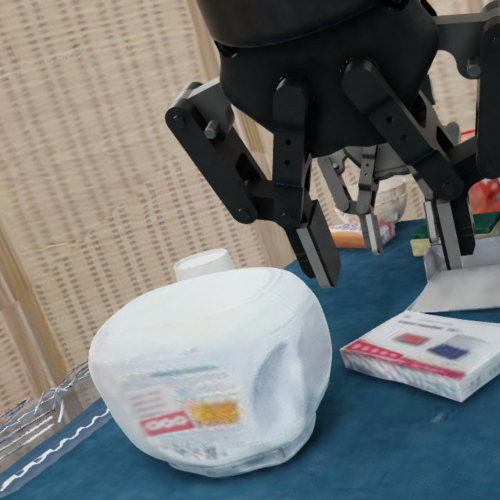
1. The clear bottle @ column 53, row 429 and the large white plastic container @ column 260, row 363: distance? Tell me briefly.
Somewhere around 232 mm.
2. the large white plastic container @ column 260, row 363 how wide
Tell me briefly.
About 166 mm.
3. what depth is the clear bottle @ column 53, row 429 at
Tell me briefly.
About 538 mm from the camera.
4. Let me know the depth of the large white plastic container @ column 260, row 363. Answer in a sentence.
The camera is 414 mm from the large white plastic container @ column 260, row 363.
